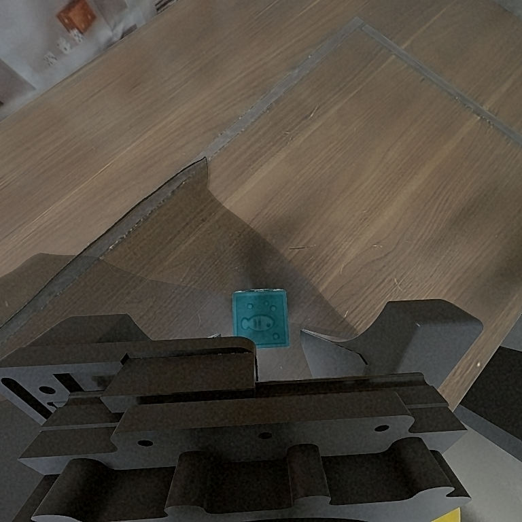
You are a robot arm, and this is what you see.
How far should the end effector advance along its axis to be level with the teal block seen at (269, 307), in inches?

About 0.7 in

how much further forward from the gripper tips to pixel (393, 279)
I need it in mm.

About 78 mm

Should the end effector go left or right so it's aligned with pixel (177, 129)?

Left

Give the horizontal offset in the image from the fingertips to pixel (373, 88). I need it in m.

0.196 m right

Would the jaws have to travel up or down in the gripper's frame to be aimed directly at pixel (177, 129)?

Up

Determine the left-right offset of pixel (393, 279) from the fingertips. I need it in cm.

18.5 cm right

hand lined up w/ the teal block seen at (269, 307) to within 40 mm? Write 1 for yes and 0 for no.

1

